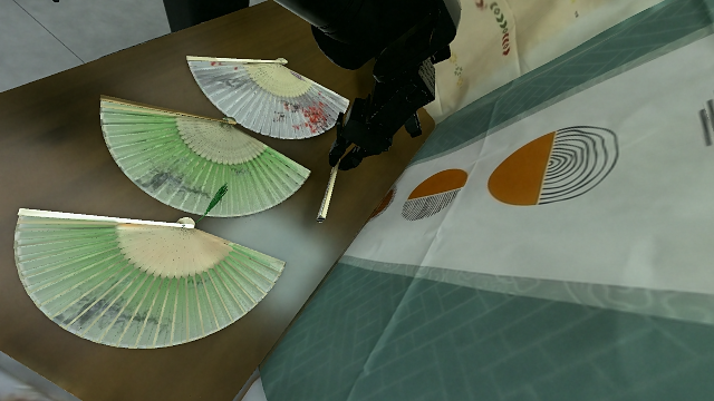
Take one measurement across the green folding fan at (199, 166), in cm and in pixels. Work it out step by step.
True size ≈ 19.2 cm
Endpoints: (191, 213), (208, 117)
Apparent size = √((208 - 191)² + (213 - 117)²) = 97 px
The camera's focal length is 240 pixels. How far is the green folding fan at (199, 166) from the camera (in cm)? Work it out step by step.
Depth = focal length × true size / apparent size = 240 × 19.2 / 97 = 47.5 cm
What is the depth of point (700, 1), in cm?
29.6
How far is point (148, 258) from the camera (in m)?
0.388
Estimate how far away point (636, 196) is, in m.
0.216
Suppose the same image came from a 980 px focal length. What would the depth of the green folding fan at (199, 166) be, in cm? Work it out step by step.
Depth = focal length × true size / apparent size = 980 × 19.2 / 97 = 194.0 cm
